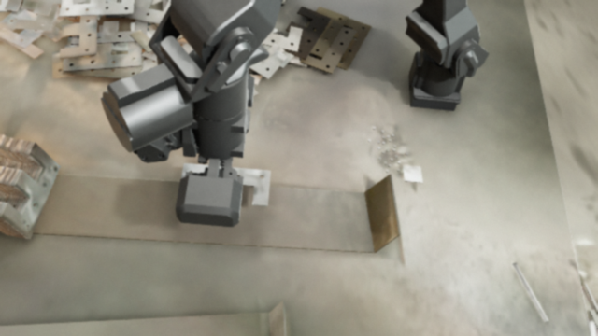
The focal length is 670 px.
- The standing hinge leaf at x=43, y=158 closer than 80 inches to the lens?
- Yes.
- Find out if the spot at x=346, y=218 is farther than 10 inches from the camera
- Yes.
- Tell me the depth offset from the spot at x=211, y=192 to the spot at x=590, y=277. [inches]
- 5.8 inches.
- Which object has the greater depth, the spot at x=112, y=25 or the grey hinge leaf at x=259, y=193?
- The spot at x=112, y=25.
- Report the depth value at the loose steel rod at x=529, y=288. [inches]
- 30.3 inches.
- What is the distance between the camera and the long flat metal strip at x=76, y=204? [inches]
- 30.8 inches.
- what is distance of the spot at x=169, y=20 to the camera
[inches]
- 22.7 inches.
